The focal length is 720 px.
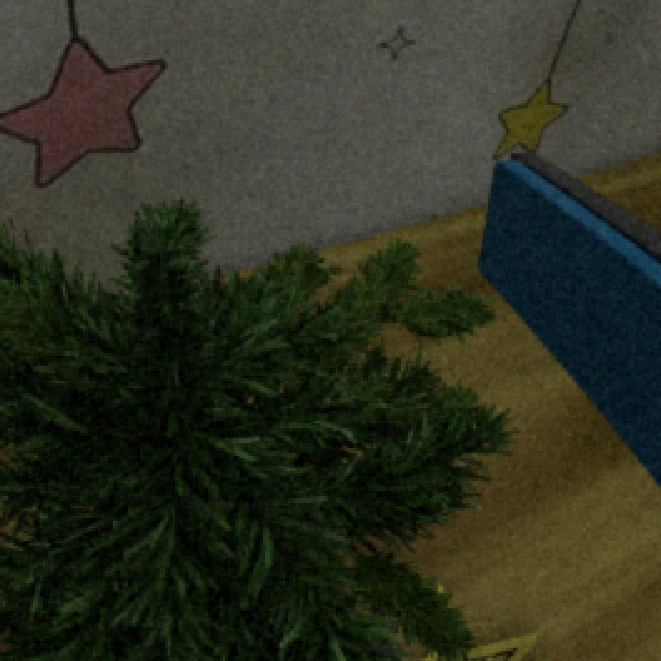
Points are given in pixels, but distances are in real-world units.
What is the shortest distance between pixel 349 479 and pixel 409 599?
0.06m

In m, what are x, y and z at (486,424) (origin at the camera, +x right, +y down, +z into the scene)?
(0.060, 0.036, 0.272)

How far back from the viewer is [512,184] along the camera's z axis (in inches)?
3.43

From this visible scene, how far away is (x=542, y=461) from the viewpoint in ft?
1.87

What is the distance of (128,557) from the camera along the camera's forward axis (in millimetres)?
179

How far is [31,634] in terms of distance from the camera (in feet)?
0.76

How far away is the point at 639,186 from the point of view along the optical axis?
0.77 metres

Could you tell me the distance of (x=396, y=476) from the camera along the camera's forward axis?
26.9cm

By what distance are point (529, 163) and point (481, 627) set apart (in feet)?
1.56

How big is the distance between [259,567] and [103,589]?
4.4 centimetres

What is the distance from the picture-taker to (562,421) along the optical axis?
59.3 cm

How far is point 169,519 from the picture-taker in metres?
0.19

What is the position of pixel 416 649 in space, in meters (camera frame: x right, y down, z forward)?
(0.069, 0.222, 0.477)

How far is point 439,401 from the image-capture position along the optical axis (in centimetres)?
29.6

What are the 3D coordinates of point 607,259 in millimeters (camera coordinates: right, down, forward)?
(28, -6, 69)

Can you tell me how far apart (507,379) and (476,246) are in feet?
0.45
